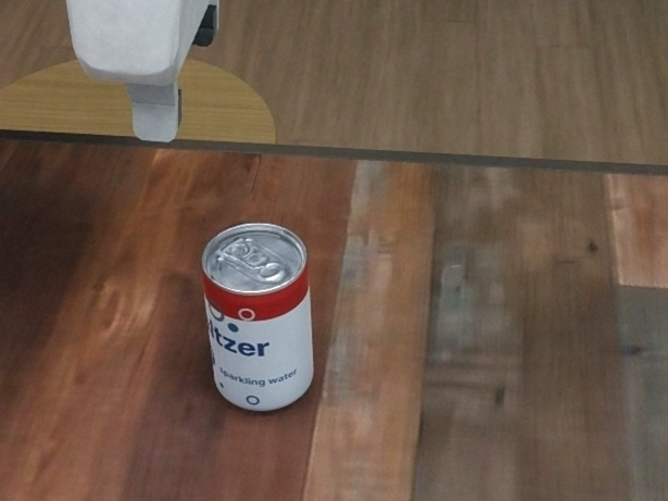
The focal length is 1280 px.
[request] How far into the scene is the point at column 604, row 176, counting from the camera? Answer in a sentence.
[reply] Along the camera's viewing axis, the point at column 604, row 176 is 81.7 cm out.
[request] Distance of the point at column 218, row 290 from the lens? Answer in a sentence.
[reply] The photo places the point at column 218, row 290 at a depth of 62.0 cm.
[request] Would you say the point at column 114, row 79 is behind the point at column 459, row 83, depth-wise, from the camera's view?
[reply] No.
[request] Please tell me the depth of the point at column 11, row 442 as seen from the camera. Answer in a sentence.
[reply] The camera depth at the point at column 11, row 442 is 65.9 cm.
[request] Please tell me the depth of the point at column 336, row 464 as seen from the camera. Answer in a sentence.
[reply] Seen from the camera, the point at column 336, row 464 lies at a depth of 64.5 cm.
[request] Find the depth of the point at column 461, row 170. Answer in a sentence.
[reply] The distance from the camera to the point at column 461, row 170 is 82.5 cm.
